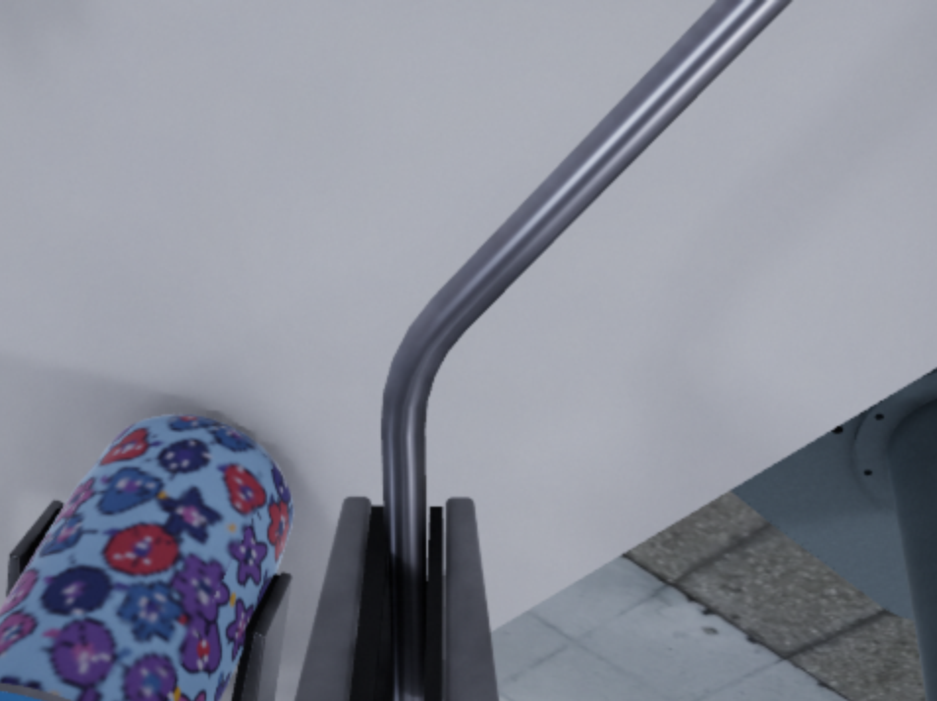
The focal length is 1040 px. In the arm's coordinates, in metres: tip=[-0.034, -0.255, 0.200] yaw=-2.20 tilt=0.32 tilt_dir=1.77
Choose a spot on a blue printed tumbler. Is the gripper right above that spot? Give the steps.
Blue printed tumbler: at (79, 627)
Going straight down, the gripper lands at: (551, 118)
Gap right in the image ~ -0.115 m
Gap up in the image ~ -0.124 m
Image right, in the arm's axes = (cos(yaw), sin(yaw)) = (cos(-2.20), sin(-2.20)) = (-0.589, -0.808)
Image up, in the arm's axes = (-sin(yaw), cos(yaw)) = (0.808, -0.589)
Move = gap right * image right + gap up * image up = -0.115 * (-0.589, -0.808) + (-0.124) * (0.808, -0.589) = (-0.032, 0.166) m
New position = tip + move = (-0.034, -0.255) + (-0.032, 0.166) = (-0.066, -0.089) m
Distance to move = sqrt((-0.032)**2 + 0.166**2) = 0.169 m
Lined up (within 0.02 m)? 0.169 >= 0.02, so no
